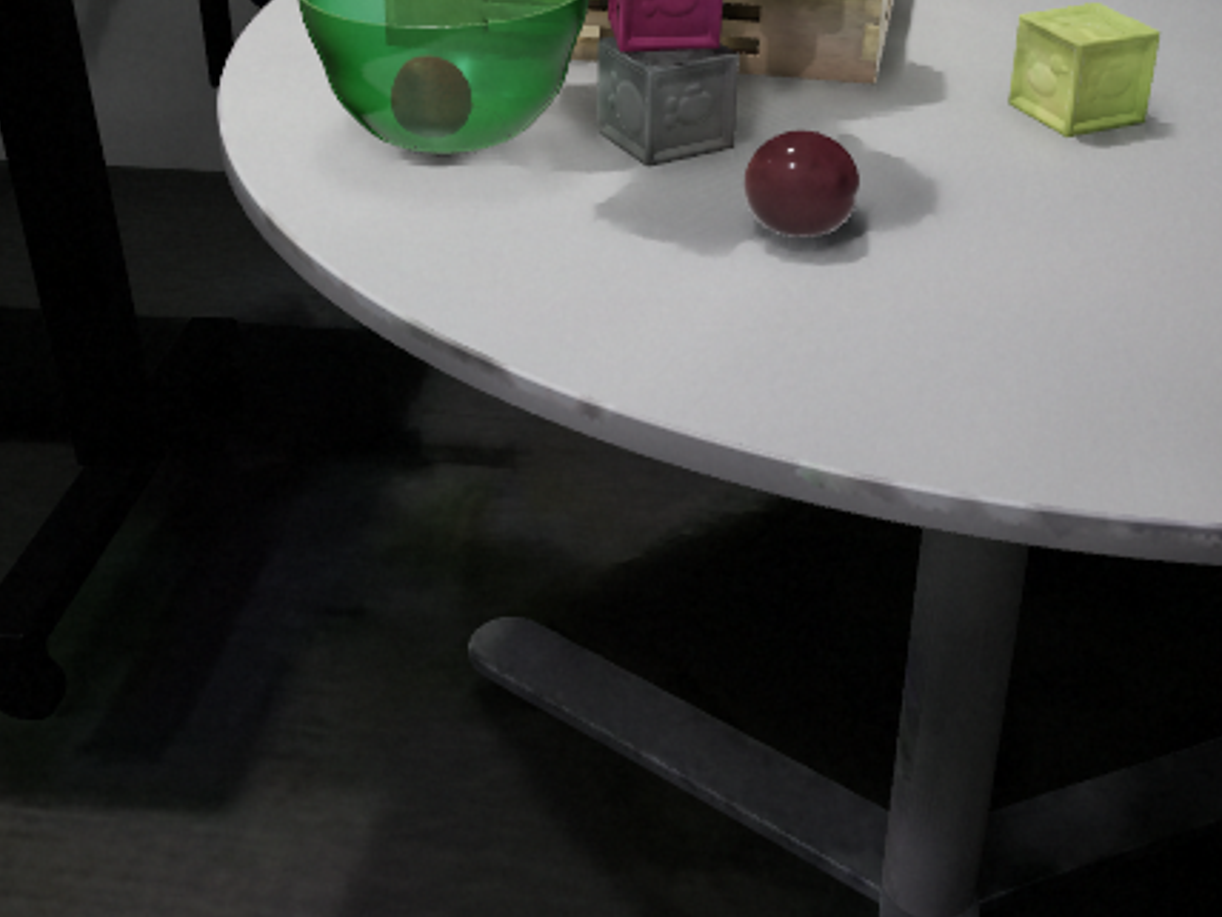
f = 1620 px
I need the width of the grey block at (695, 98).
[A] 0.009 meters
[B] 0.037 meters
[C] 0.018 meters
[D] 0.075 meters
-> D
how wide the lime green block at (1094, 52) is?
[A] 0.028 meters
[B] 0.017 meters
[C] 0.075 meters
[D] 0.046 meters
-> C
